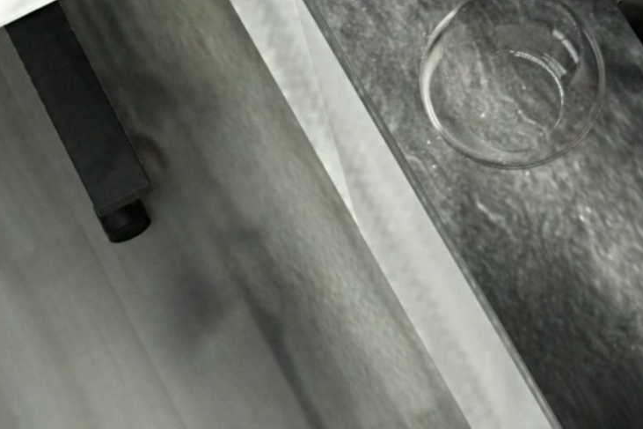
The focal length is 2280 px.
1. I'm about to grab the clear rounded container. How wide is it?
It measures about 0.12 m.
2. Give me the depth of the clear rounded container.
About 1.50 m from the camera.
